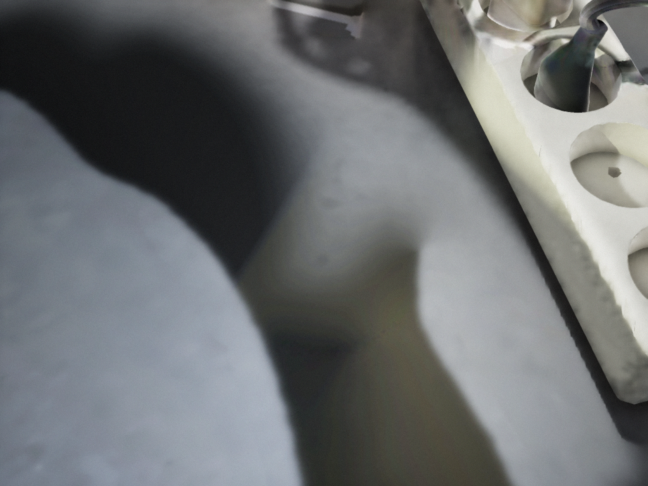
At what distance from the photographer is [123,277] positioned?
0.300m

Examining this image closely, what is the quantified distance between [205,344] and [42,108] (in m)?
0.142

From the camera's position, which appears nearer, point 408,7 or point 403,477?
point 403,477

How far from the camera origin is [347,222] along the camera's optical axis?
0.313 m

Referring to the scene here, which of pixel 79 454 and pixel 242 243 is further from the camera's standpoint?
pixel 242 243

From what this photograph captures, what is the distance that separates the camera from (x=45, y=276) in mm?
301

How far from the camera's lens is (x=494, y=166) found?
328mm

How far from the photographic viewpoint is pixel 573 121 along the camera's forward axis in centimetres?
29.1

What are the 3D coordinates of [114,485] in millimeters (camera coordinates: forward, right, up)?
(258, -69, -81)

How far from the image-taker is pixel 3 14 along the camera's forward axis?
0.381m

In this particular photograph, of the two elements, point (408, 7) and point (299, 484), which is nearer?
point (299, 484)

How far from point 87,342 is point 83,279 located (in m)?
0.027

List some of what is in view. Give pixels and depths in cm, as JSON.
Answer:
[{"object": "black plug", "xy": [572, 87], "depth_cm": 29.2}]

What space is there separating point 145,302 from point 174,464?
0.064 metres

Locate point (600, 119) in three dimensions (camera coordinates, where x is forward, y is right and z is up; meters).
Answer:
(0.291, 0.104, 0.046)

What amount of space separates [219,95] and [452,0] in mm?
110

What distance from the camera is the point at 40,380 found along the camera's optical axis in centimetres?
27.8

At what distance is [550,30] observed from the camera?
1.038 feet
